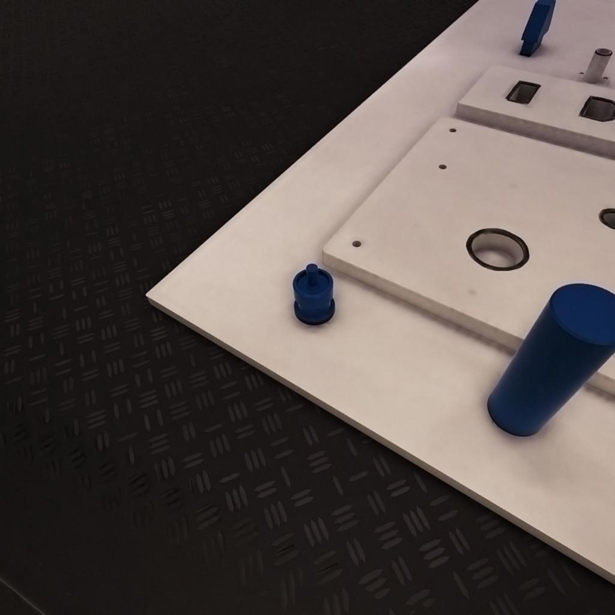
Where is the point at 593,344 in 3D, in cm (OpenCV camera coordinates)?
(5.6, 0.7, 8.5)

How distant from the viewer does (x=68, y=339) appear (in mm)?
160

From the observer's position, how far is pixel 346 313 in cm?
15.2

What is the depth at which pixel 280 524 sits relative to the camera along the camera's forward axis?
11.8cm

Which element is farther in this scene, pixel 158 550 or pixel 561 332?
pixel 158 550

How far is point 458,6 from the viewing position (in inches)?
13.31

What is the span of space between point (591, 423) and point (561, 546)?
0.119 feet

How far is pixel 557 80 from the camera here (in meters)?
0.229

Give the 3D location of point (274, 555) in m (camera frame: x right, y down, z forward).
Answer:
(-0.009, 0.066, 0.115)

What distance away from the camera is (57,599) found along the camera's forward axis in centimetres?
12.8

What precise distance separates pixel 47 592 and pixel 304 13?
39.6 centimetres

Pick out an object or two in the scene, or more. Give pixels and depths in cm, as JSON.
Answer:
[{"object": "blue peg", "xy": [586, 344], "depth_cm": 8.5}, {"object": "blue block", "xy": [542, 14], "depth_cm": 25.0}]

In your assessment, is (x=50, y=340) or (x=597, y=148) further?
(x=597, y=148)

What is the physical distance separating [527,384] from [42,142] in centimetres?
27.4

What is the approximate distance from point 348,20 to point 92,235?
0.269 m

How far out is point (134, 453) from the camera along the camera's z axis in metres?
0.132

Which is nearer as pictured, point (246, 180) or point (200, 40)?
point (246, 180)

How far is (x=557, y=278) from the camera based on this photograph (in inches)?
5.74
